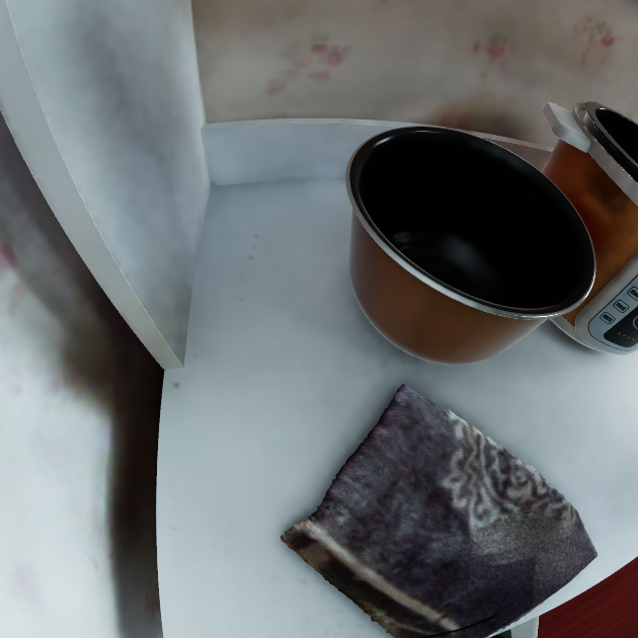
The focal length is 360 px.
The camera sees the patterned towel at (472, 571) at a depth of 22 centimetres.
A string stretched from the point at (376, 151) to the patterned towel at (472, 571) would measure 37 centimetres.
As for the point at (530, 416) and the point at (327, 636), the farther away is the point at (530, 416).
